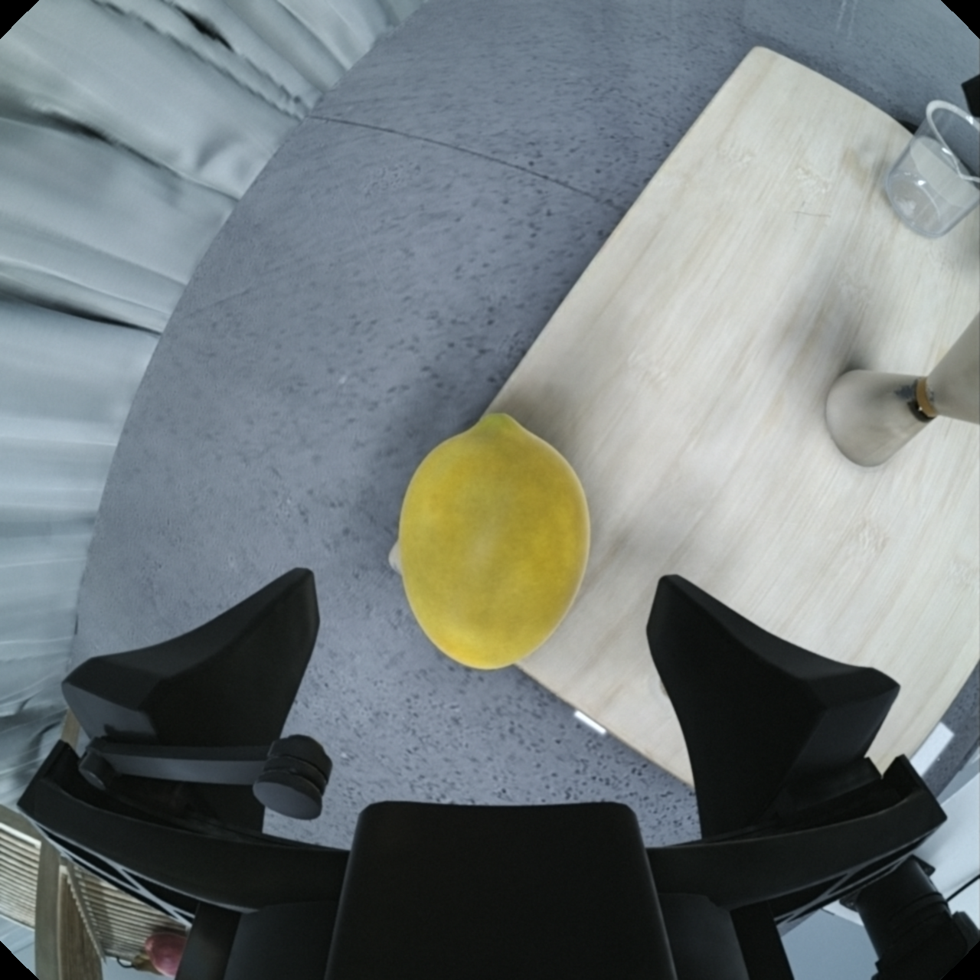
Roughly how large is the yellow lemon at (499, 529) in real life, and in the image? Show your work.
True size ≈ 7.0 cm
Opposite edges: (426, 633), (556, 450)
Apparent size = √((556 − 426)² + (633 − 450)²) = 224 px
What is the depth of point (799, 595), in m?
0.15
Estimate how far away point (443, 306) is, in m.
0.22
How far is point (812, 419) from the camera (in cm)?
15.4
